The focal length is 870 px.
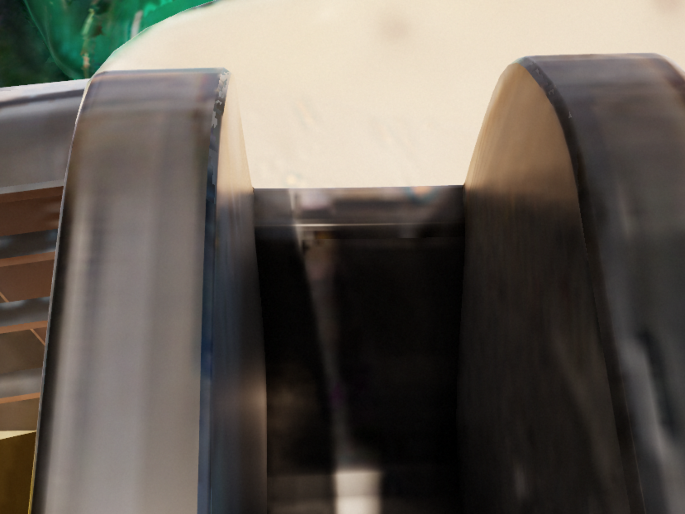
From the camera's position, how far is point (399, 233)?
11.1cm

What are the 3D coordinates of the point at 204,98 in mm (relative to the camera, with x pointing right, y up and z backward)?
(-12, 14, -77)

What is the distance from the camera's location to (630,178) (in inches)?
2.79

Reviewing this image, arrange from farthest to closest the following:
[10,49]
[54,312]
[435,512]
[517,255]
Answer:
1. [10,49]
2. [435,512]
3. [517,255]
4. [54,312]

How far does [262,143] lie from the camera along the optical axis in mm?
194

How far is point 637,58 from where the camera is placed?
84mm

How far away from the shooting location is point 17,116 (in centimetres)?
20.8

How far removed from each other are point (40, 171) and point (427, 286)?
0.389 feet

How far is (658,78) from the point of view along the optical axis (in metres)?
0.079

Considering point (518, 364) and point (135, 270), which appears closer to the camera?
point (135, 270)

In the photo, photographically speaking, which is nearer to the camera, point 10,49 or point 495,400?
point 495,400

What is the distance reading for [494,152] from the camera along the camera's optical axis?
95mm

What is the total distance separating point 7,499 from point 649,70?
71 mm

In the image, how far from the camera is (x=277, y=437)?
0.127 metres

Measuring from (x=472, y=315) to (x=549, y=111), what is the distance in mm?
39

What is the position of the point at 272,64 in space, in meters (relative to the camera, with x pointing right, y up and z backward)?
(-0.016, 0.045, -0.202)

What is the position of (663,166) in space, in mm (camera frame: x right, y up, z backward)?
(26, 7, -71)

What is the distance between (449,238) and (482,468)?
0.095 feet

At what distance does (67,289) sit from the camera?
0.216 ft

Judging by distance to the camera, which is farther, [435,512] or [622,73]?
[435,512]

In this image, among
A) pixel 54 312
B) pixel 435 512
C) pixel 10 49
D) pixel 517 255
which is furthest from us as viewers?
pixel 10 49

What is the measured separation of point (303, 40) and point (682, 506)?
6.42 inches
